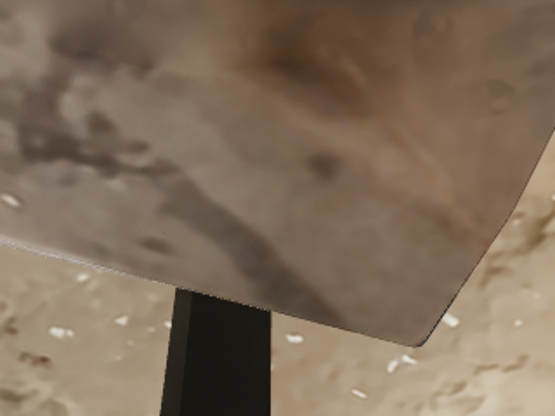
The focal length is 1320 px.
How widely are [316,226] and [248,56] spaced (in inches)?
1.97

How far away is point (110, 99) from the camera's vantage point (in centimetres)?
32.6

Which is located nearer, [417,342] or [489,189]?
[489,189]

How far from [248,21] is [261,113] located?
0.024m

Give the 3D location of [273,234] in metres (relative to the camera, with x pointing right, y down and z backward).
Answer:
(-0.001, 0.007, -0.345)

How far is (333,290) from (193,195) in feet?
0.153

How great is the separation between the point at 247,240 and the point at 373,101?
0.166 ft

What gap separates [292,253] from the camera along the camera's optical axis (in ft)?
1.140

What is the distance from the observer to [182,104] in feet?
1.073

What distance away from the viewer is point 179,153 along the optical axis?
13.13 inches

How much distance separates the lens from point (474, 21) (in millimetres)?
317

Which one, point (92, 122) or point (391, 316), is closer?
point (92, 122)

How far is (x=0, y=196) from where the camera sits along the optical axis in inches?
13.35

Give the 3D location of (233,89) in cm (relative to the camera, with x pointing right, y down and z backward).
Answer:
(-1.1, -2.9, -32.5)

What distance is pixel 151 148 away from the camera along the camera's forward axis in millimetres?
333

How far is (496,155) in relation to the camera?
334mm

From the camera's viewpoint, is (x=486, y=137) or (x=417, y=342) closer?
(x=486, y=137)

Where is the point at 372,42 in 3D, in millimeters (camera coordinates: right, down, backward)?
(23, -40, -320)

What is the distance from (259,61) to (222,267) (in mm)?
59

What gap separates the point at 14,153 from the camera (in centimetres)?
33.3

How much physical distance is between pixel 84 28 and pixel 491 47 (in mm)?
98
